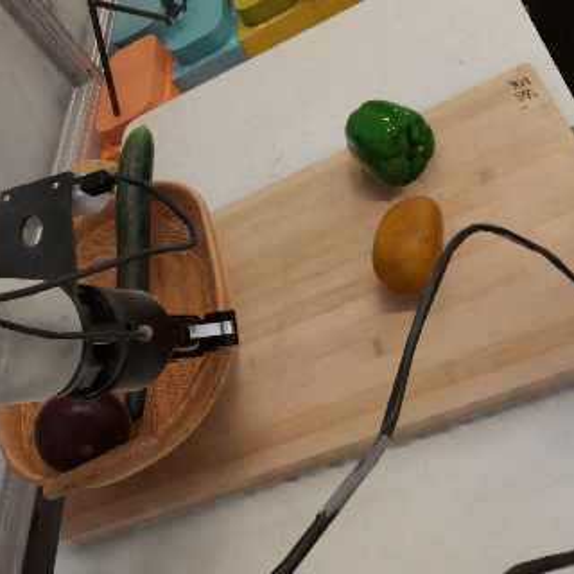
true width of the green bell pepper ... 91 mm
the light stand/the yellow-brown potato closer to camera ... The yellow-brown potato
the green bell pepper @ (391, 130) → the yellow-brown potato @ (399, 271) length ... 157 mm
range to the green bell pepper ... 684 mm
